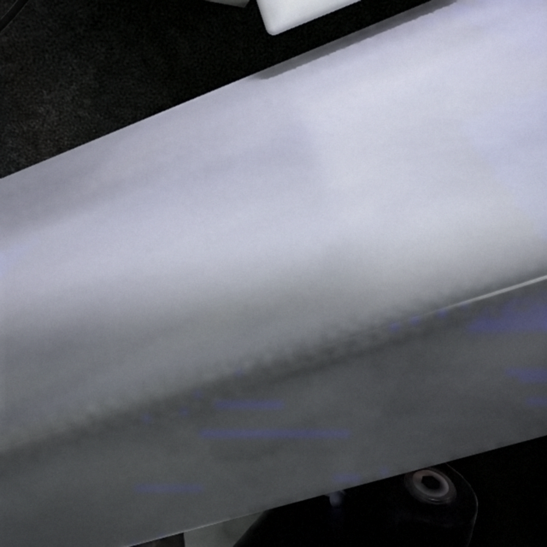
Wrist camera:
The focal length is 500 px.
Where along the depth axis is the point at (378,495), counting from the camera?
Roughly 6.8cm.
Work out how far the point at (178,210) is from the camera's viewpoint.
Roughly 7.9cm.
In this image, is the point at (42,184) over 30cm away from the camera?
No.
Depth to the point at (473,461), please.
Roughly 8.3cm.
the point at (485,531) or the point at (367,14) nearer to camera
The point at (485,531).
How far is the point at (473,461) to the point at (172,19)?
Roughly 83.4cm.
